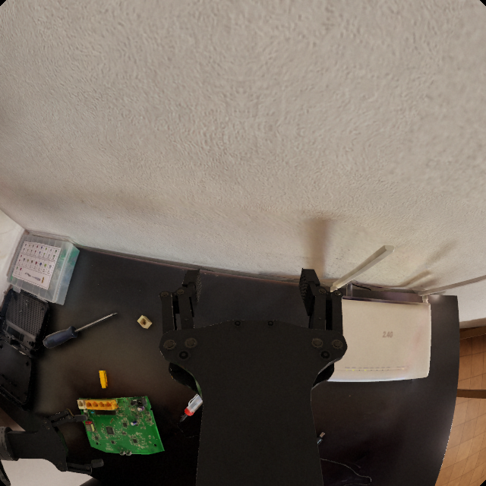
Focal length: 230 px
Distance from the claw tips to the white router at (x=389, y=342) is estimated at 10.9 inches.
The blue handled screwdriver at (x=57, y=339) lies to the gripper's left.
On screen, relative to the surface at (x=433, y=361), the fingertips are higher.
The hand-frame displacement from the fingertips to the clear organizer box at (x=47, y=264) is 15.6 inches to the left, 4.3 inches down and 5.9 inches forward.
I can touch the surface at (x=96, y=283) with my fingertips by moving 11.0 inches to the left, 5.8 inches down and 6.1 inches forward.
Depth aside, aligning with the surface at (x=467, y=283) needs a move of 12.3 inches to the right and 2.2 inches down.
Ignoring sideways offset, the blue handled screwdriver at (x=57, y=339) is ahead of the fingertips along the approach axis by 1.8 inches.
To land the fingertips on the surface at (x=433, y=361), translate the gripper 13.5 inches to the right, 9.1 inches down and 0.4 inches forward.
